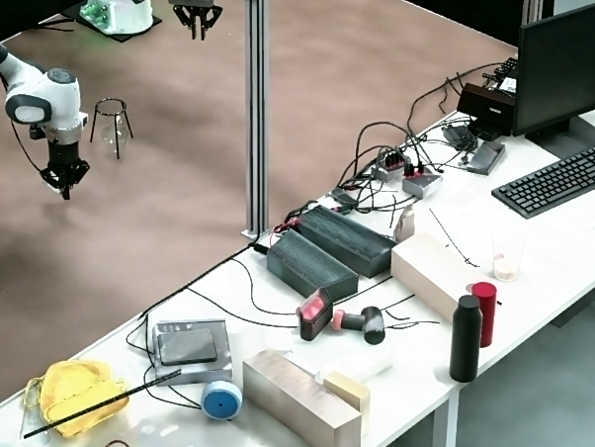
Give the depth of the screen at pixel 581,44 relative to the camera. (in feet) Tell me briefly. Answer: Roughly 16.3 feet.
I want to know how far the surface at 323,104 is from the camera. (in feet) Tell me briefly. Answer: Somewhere near 17.6 feet.
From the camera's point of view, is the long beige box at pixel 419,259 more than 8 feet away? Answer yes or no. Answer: yes
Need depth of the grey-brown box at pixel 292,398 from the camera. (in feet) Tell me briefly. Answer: 13.8 feet.
